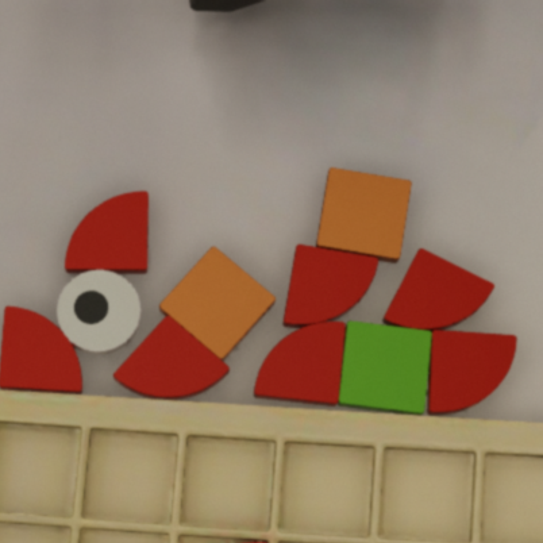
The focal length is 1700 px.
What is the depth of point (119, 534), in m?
0.486
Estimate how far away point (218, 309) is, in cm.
49.8
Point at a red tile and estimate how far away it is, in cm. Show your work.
Position in the image: (124, 228)
Edges: (72, 232), (148, 232)
Apparent size = 148 - 72 = 76 px
True size ≈ 2.2 cm
Depth = focal length * true size / apparent size = 1700 * 2.2 / 76 = 49.2 cm
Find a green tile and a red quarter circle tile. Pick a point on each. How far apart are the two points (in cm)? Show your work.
Green tile: pixel (399, 370), depth ≈ 49.2 cm
Red quarter circle tile: pixel (309, 300), depth ≈ 49.8 cm
Gap in the image plane ≈ 3.2 cm
Depth gap = 49.8 - 49.2 = 0.6 cm
Distance = sqrt(gap in the image plane^2 + depth gap^2) = sqrt(3.2^2 + 0.6^2) = 3.3 cm
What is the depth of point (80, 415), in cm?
49.2
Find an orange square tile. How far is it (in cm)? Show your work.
Position in the image: (349, 196)
Edges: (321, 208), (404, 222)
Apparent size = sqrt((404 - 321)^2 + (222 - 208)^2) = 84 px
True size ≈ 2.5 cm
Depth = focal length * true size / apparent size = 1700 * 2.5 / 84 = 50.6 cm
